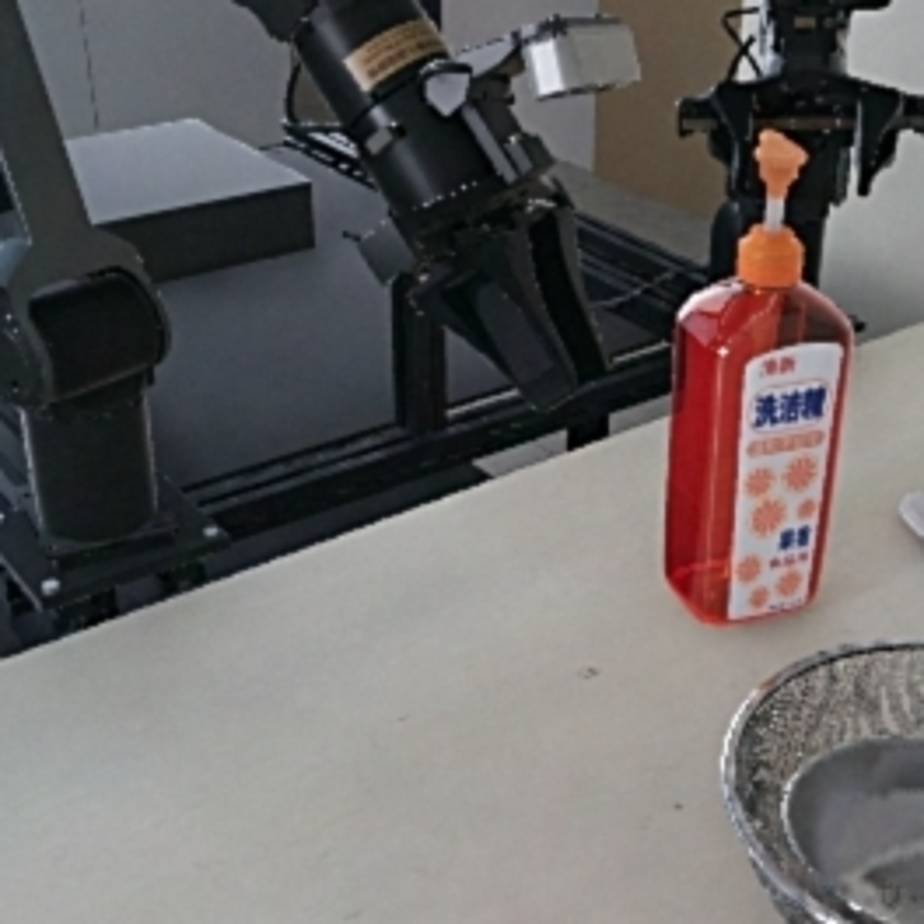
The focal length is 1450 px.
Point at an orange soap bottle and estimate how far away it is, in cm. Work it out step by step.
Pixel: (775, 376)
Edge pixels: (732, 622), (786, 140)
Apparent size = √((786 − 732)² + (622 − 140)²) = 485 px
Real size ≈ 28.8 cm
Depth = focal length × real size ÷ apparent size = 1450 × 28.8 ÷ 485 = 86.1 cm
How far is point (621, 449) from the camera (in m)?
1.10
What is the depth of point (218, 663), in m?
0.85
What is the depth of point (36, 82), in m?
0.81
